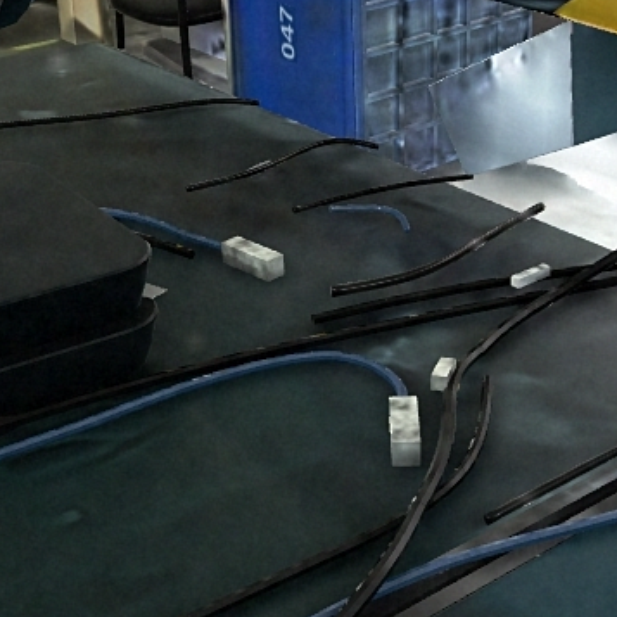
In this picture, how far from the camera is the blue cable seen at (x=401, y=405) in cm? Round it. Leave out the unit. 55
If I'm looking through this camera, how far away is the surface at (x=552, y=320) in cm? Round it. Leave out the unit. 64
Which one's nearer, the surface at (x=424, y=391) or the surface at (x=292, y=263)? surface at (x=424, y=391)
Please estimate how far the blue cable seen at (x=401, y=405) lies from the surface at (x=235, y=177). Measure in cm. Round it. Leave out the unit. 28
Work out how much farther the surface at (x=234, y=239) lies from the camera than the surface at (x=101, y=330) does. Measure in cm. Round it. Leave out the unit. 13
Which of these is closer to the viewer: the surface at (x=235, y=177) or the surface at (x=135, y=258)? surface at (x=135, y=258)
